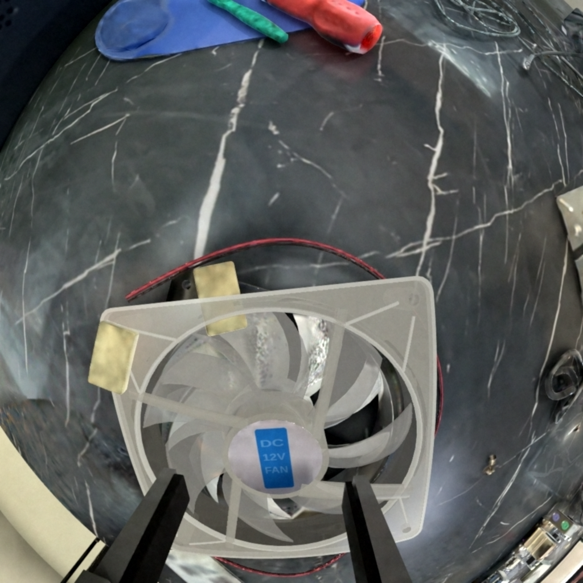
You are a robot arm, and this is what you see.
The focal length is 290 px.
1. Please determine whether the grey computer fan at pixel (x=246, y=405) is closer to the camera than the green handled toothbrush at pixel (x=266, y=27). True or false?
true
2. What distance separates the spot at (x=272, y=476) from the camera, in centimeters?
9.2cm
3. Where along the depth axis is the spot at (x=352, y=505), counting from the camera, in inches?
2.5in
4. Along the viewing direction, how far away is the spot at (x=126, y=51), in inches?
5.4in
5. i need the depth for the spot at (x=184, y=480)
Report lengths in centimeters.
7.3cm
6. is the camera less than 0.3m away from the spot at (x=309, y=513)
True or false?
true
